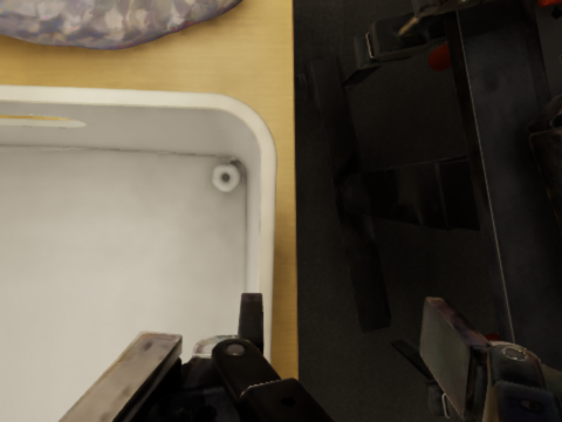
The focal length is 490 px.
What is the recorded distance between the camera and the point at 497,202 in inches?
11.37

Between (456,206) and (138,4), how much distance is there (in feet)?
1.209

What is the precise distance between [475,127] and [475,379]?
0.621ft

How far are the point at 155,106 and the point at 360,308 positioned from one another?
0.967 meters

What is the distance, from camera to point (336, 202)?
1090mm

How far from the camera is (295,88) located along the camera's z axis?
110.1 cm

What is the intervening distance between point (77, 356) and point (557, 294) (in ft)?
1.049

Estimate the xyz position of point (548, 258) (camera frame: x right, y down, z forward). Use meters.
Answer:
(0.157, 0.028, 0.293)

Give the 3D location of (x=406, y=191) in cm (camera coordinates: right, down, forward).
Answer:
(16.5, -2.5, 64.8)

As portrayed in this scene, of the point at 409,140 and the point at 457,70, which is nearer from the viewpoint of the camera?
the point at 457,70

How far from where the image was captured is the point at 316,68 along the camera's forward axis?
1.067 meters

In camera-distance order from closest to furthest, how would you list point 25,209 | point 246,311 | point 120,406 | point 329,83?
point 120,406 < point 246,311 < point 25,209 < point 329,83

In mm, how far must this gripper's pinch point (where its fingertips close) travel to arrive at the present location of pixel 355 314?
998

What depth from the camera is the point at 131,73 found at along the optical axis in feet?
1.164

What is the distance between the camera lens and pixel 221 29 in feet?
1.181

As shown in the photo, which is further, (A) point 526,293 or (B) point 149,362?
(A) point 526,293

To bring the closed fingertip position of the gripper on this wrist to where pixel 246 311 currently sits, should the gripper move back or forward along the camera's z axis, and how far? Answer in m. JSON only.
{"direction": "back", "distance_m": 0.024}

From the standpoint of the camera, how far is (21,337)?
0.342 m

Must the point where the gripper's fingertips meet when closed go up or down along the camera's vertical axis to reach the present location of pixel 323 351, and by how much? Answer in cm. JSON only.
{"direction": "down", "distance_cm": 28.7}

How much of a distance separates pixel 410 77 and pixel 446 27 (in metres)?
0.875

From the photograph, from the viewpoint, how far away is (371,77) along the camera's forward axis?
111.6cm

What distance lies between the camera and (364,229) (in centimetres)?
109.4

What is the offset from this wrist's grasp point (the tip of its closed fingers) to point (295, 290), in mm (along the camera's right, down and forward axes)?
(-10, 23, 203)

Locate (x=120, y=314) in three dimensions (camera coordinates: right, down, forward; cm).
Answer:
(-11.7, 7.5, 34.9)

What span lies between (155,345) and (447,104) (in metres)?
1.138

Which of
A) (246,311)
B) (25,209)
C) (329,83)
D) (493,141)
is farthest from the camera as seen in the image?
(329,83)

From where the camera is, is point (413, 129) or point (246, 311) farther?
point (413, 129)
